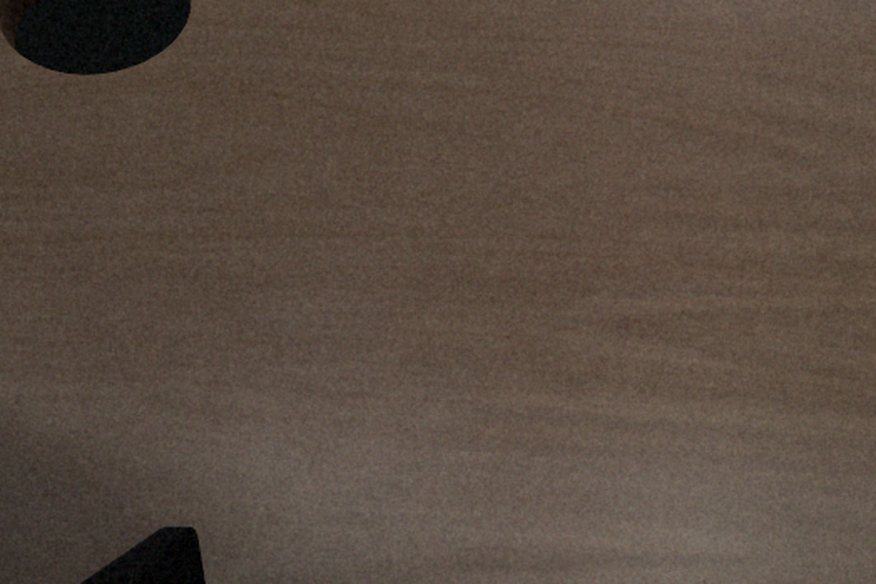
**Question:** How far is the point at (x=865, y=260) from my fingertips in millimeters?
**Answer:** 217

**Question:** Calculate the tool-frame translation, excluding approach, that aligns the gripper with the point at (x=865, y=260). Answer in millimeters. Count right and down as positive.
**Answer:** [67, 75]

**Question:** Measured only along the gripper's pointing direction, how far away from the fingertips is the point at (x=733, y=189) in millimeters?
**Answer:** 205

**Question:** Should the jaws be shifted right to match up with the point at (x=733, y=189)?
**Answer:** yep

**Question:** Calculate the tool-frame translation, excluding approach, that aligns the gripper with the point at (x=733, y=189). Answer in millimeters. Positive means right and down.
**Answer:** [33, 61]

